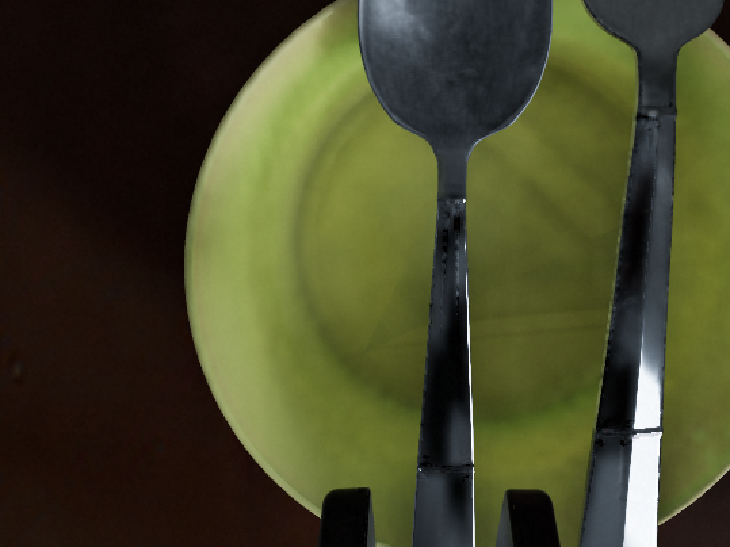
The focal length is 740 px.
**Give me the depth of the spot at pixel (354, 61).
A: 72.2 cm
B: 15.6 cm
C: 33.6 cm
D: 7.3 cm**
B

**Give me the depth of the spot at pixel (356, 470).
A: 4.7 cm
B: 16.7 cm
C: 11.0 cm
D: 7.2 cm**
B

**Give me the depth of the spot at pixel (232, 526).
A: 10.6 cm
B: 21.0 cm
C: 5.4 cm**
B

